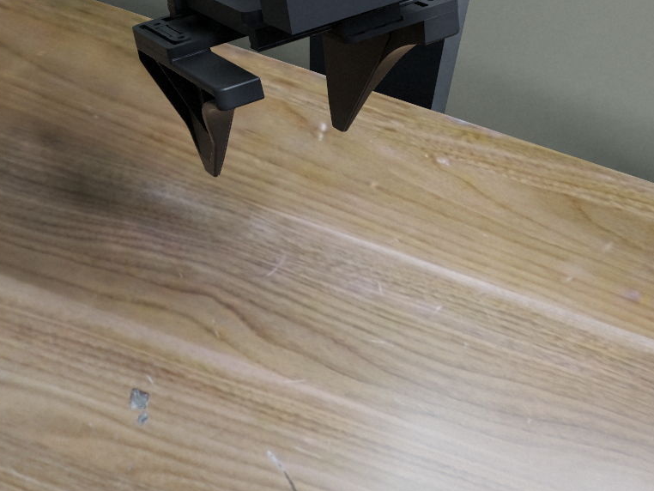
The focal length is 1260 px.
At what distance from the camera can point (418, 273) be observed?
834 mm

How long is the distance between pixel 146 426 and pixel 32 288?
12.2 centimetres

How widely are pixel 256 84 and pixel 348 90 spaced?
121 mm

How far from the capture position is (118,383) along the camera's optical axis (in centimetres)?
80.6

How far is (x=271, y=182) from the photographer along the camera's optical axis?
0.856 metres

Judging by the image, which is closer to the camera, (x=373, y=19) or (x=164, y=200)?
(x=373, y=19)

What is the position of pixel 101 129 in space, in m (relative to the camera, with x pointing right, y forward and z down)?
(-0.156, 0.869, -0.081)

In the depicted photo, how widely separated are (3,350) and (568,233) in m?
0.382

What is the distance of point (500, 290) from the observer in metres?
0.831

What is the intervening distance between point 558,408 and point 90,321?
1.010 ft

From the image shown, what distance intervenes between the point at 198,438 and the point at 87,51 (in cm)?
29.1

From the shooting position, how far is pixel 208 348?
0.815m

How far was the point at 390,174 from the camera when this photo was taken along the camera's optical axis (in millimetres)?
859

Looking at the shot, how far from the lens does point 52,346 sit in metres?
0.814

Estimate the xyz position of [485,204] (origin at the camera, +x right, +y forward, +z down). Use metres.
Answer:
(0.107, 0.852, -0.028)

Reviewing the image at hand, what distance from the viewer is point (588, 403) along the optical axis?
805 millimetres

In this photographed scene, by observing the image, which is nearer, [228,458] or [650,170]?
[228,458]

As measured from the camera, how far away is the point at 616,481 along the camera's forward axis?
0.787 meters

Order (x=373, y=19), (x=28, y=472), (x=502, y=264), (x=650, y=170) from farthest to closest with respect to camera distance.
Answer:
(x=650, y=170) → (x=502, y=264) → (x=28, y=472) → (x=373, y=19)

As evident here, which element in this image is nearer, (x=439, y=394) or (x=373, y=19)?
(x=373, y=19)

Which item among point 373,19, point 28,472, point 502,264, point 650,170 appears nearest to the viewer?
point 373,19

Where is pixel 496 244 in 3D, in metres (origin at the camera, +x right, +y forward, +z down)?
(0.114, 0.842, -0.001)

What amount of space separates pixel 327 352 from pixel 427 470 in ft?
0.326
